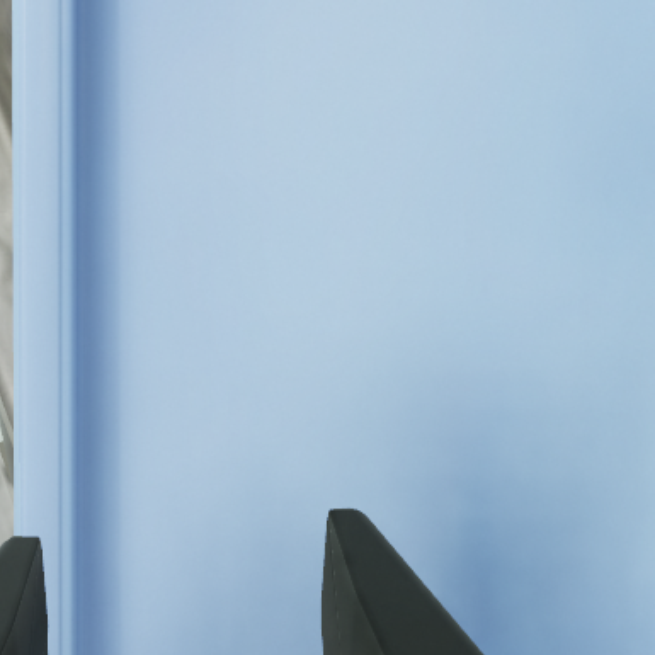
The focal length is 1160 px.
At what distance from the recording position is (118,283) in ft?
0.681

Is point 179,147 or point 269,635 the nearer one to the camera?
point 179,147

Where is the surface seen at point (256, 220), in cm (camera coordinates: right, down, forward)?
(-1.4, -2.0, 22.0)

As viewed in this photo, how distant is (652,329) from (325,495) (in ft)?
0.302

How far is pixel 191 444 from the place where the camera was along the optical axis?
222mm

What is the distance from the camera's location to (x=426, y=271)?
244 millimetres

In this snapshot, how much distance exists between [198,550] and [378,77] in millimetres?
98

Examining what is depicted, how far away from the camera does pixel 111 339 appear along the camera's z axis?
8.23 inches

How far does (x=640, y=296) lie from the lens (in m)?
0.277

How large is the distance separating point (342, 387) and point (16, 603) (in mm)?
147

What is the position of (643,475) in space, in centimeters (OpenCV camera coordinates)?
(7.3, 3.4, 28.7)

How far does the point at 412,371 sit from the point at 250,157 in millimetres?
59

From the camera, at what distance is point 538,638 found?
27.8 centimetres

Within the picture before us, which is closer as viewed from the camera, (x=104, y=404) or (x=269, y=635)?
(x=104, y=404)

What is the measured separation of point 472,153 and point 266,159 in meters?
0.049

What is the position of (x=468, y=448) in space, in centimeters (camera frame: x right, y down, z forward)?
(3.0, 2.5, 25.8)

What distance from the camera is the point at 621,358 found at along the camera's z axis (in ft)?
0.909

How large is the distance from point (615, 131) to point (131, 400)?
0.126 m

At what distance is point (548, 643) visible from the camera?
0.918ft

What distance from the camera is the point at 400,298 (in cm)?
24.1
